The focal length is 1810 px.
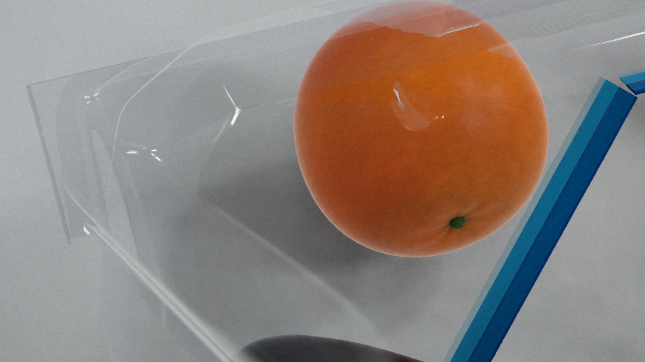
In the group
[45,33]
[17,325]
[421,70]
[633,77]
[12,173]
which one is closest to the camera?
[633,77]

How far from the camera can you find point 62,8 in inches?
25.36

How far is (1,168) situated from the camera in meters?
0.598

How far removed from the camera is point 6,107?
0.614 meters

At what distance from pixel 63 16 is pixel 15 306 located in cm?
12.4

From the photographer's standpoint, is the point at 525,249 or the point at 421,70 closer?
the point at 525,249

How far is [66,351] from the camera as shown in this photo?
0.557m

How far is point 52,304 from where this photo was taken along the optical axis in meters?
0.567

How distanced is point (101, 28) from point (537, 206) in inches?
10.91

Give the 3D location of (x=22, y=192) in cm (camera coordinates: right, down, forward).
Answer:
(-9.9, 0.4, 59.3)

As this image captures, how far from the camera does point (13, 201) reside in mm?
590

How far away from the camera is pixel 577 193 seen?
39.7cm

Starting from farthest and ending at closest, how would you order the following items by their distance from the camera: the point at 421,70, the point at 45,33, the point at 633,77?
the point at 45,33
the point at 421,70
the point at 633,77

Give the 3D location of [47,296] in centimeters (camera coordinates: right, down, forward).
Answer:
(-8.6, 3.7, 56.9)

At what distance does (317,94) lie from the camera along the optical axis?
0.531 metres

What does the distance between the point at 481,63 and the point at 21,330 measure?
0.166 m

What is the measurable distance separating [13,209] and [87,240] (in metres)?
0.027

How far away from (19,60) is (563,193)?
282 mm

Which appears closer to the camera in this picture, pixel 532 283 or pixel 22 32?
pixel 532 283

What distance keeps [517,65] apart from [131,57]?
0.160 m

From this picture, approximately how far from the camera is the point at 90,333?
56.2cm

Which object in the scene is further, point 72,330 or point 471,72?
point 72,330

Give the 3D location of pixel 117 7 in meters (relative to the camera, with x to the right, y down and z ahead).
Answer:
(-0.073, -0.062, 0.646)
